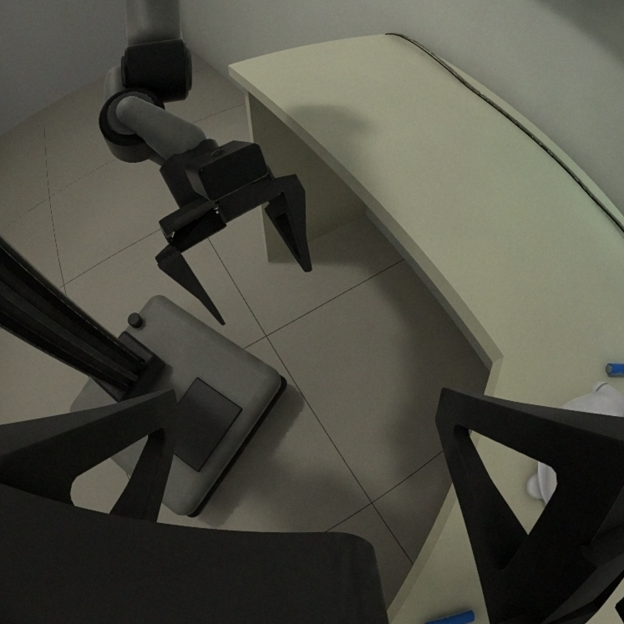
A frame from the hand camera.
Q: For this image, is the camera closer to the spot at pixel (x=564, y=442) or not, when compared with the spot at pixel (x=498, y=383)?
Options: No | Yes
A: Yes
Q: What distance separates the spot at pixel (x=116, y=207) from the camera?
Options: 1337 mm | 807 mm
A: 1337 mm
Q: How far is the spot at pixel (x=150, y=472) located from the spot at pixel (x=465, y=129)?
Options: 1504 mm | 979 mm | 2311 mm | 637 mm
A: 637 mm
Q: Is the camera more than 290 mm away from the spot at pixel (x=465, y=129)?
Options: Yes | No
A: Yes
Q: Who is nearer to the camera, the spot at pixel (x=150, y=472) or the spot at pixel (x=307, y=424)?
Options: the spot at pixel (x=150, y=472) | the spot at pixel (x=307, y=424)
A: the spot at pixel (x=150, y=472)
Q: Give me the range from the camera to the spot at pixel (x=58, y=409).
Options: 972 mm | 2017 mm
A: 972 mm
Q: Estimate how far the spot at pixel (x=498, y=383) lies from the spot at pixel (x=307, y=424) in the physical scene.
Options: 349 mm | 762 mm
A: 762 mm
